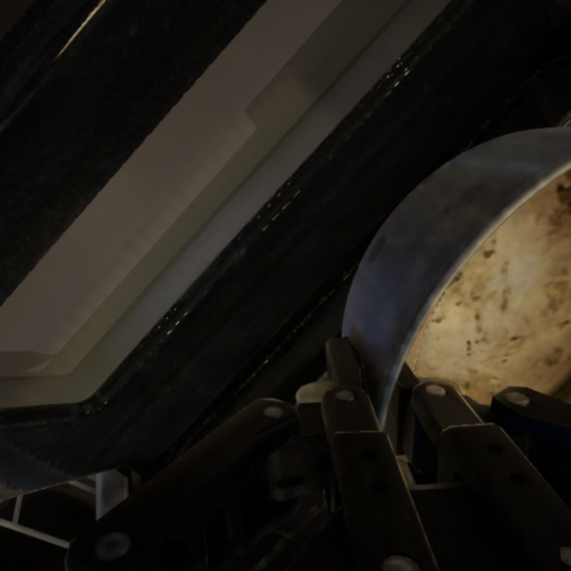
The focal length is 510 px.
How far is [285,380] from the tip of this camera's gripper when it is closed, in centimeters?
42.8

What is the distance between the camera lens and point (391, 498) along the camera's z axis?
0.09 metres

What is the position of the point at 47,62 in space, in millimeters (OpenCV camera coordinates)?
(-76, -72, 164)

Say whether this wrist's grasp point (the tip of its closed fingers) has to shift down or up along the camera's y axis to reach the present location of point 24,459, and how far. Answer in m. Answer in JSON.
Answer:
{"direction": "down", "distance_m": 0.087}

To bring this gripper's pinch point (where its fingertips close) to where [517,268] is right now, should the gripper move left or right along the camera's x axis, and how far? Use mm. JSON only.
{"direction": "right", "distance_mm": 68}

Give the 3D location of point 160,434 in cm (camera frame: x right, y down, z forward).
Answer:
(-12.0, 14.3, 48.8)

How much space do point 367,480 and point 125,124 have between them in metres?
0.17

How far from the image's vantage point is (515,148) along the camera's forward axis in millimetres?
149

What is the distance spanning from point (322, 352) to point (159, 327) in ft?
0.90

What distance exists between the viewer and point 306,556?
0.08 meters

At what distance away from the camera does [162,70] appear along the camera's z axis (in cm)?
19.6

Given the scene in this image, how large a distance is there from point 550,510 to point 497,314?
13.9 centimetres

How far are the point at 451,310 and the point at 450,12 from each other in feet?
0.75

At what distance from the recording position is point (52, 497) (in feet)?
2.37

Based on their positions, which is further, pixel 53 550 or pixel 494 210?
pixel 53 550

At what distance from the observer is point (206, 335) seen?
401mm

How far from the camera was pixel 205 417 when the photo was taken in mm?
587

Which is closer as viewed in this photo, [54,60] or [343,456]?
[343,456]

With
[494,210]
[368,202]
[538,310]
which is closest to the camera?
[494,210]

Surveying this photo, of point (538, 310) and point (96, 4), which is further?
point (538, 310)

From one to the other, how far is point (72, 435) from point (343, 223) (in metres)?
0.27

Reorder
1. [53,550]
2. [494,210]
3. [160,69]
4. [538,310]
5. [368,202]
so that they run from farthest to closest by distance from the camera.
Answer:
[53,550], [368,202], [538,310], [160,69], [494,210]

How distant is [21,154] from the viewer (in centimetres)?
17.9

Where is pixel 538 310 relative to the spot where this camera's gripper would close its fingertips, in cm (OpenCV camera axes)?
(8.3, -1.6, 4.4)

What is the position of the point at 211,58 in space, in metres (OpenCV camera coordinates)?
(-0.030, -0.093, 0.208)

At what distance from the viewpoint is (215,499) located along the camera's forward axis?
0.10 metres

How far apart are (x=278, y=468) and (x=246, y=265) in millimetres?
255
